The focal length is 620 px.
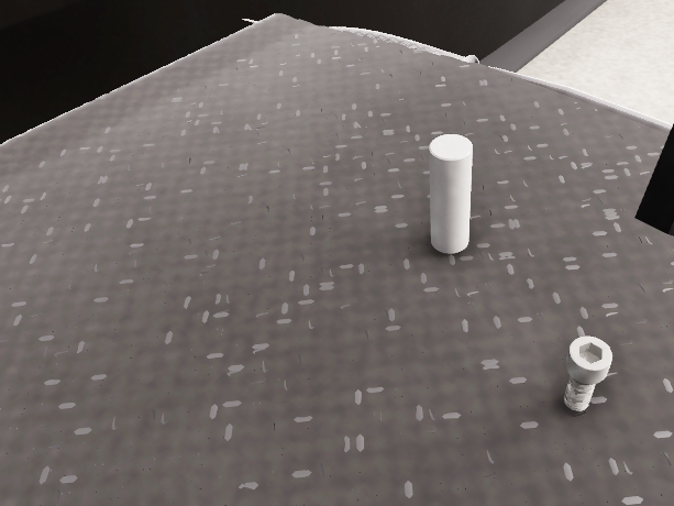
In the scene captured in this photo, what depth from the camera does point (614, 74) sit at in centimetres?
176.0

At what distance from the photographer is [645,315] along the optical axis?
0.222 metres

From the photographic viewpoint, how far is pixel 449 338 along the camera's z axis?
0.226 metres

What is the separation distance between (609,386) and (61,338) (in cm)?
20.5

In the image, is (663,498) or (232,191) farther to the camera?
(232,191)

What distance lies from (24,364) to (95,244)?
0.063 m

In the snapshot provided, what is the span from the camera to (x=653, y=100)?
1.647m

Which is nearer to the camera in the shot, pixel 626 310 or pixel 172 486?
pixel 172 486

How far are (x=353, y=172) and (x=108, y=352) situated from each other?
13.5cm

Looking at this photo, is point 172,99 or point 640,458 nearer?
point 640,458

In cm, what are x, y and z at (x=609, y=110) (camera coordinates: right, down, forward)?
(14.3, -7.5, 31.3)

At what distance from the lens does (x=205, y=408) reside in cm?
21.9

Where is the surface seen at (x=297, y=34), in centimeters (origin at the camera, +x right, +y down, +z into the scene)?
(-2.5, -14.2, 40.8)

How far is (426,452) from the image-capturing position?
0.196 metres

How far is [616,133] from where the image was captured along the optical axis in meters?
0.299

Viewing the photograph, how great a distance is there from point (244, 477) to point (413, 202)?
0.141m

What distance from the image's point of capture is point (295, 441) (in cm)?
20.6

